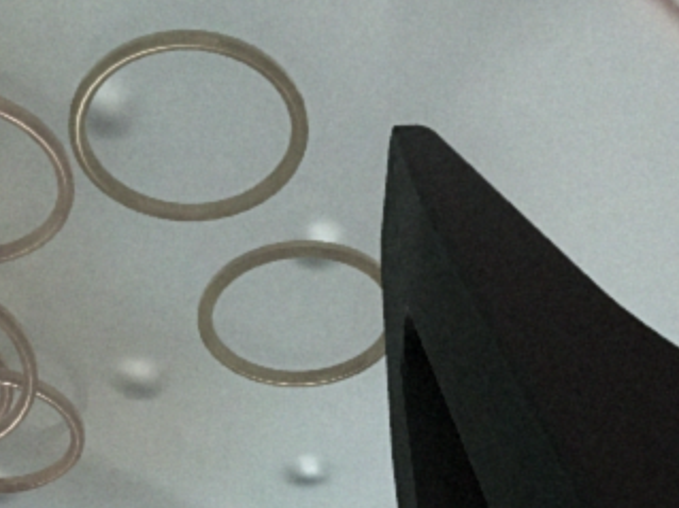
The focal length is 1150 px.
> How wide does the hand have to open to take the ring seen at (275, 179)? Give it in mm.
A gripper closing on the ring seen at (275, 179) needs an opening of about 20mm.
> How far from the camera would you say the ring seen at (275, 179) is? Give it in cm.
Measured from the camera, the ring seen at (275, 179) is 9.8cm away.
